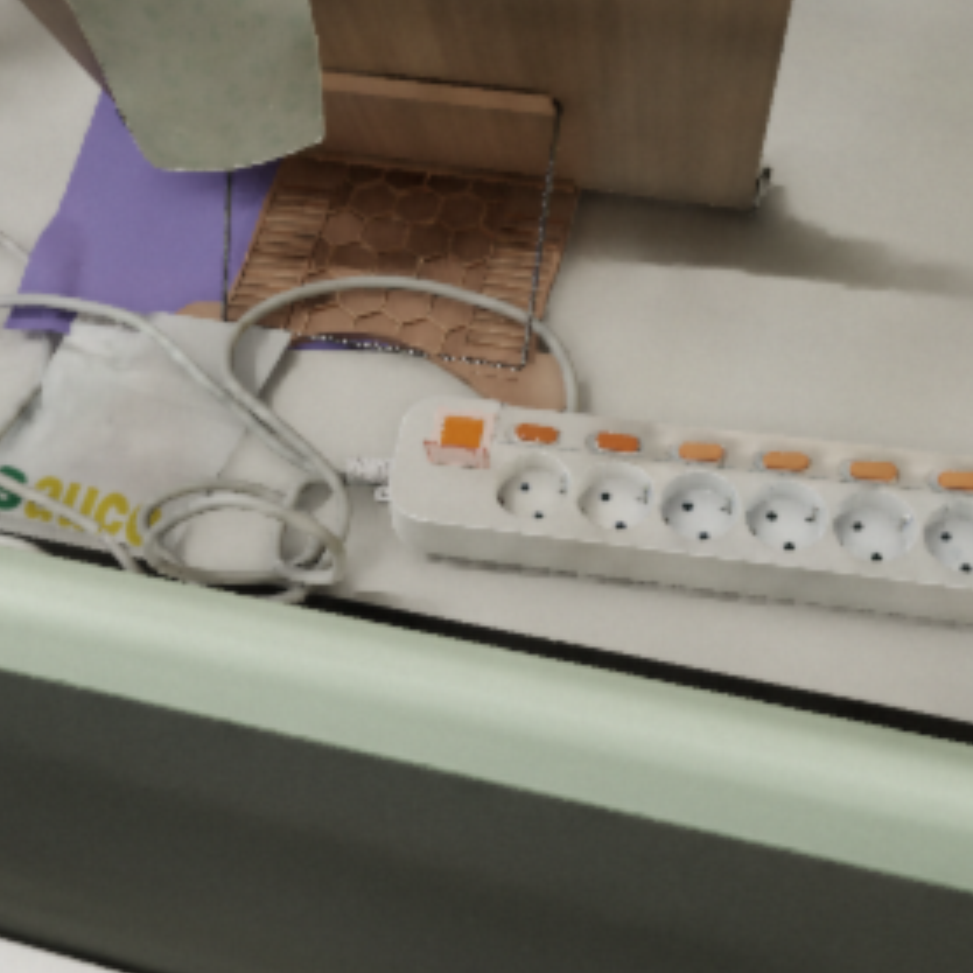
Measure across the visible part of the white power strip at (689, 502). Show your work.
True size ≈ 8.2 cm
Edges: (680, 584), (698, 427)
Size in pixels = √((698 − 680)² + (584 − 427)²) = 158 px
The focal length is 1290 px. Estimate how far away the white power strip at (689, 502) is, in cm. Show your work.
Distance = focal length × true size ÷ size in pixels = 1290 × 8.2 ÷ 158 = 66.9 cm
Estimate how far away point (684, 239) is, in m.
0.767
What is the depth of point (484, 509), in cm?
65.3
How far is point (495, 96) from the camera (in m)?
0.676
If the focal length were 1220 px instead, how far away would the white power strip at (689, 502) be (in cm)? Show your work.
Distance = focal length × true size ÷ size in pixels = 1220 × 8.2 ÷ 158 = 63.3 cm
